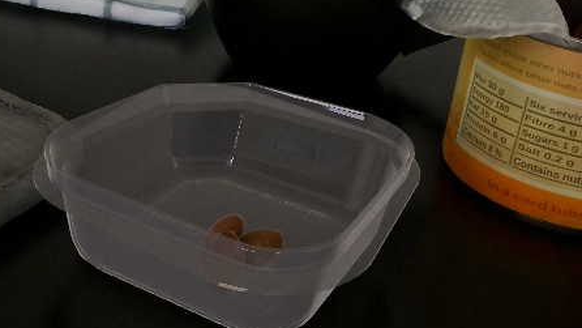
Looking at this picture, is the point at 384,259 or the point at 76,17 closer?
the point at 384,259

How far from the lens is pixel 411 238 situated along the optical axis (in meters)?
0.228

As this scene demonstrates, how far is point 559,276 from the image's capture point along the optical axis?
0.219 metres

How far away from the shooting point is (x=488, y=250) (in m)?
0.227

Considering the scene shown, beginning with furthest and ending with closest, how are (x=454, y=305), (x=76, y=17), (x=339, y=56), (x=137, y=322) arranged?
(x=76, y=17) > (x=339, y=56) > (x=454, y=305) > (x=137, y=322)

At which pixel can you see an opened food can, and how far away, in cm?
(504, 139), 23.9 cm

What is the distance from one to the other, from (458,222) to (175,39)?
0.588ft

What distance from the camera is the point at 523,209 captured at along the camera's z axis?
0.242m

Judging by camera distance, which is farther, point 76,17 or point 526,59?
point 76,17

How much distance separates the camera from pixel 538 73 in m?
0.224

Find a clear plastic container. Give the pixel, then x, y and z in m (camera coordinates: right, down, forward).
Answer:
(342, 188), at (0.016, 0.008, 0.233)

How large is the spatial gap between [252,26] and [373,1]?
0.049 m

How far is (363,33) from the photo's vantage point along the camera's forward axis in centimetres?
29.2

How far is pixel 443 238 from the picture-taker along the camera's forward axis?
230 mm

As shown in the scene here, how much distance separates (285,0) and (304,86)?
0.148ft

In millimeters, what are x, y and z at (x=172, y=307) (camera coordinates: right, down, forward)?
(-29, 36, 188)

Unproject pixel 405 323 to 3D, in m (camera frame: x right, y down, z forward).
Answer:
(0.029, 0.040, 0.193)

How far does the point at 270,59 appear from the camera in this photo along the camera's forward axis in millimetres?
305

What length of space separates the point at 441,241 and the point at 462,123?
0.156 ft
